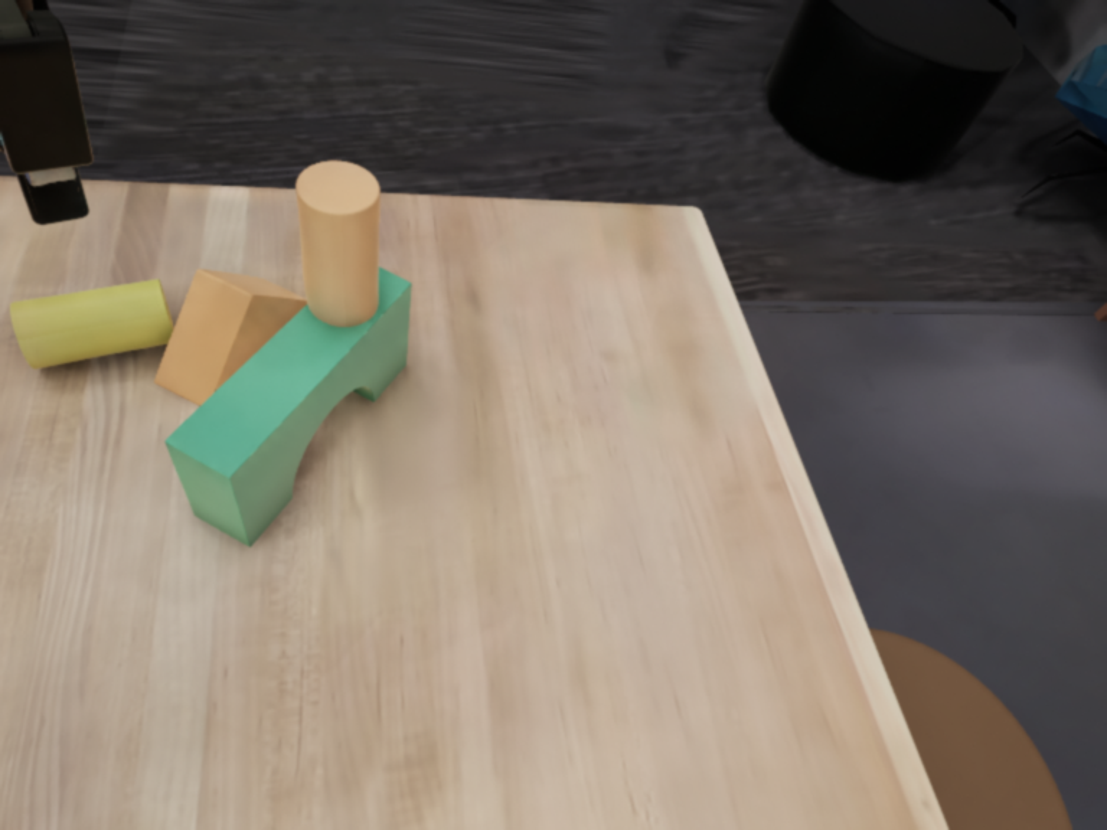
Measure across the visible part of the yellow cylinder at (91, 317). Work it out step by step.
Actual size ≈ 3.7 cm
Opposite edges: (86, 291), (98, 355)
Apparent size = √((98 - 86)² + (355 - 291)²) = 65 px
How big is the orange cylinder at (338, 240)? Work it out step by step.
Actual size ≈ 8.5 cm
Opposite edges: (338, 161), (338, 327)
Apparent size = 327 - 161 = 166 px
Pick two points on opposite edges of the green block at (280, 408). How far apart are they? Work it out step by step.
Actual size ≈ 16.4 cm
Opposite edges: (193, 511), (394, 275)
Apparent size = √((394 - 193)² + (511 - 275)²) = 310 px
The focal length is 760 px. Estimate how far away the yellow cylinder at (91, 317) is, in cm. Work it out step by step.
Distance = focal length · actual size / apparent size = 760 · 3.7 / 65 = 43.3 cm
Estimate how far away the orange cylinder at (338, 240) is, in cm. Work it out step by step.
Distance = focal length · actual size / apparent size = 760 · 8.5 / 166 = 38.9 cm
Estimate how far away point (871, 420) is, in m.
1.91
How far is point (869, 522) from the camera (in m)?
1.73
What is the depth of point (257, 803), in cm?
33.8
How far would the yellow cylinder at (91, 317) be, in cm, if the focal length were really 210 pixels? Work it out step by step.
Distance = focal length · actual size / apparent size = 210 · 3.7 / 65 = 12.0 cm
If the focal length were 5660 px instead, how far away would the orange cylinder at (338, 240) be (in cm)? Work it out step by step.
Distance = focal length · actual size / apparent size = 5660 · 8.5 / 166 = 289.8 cm
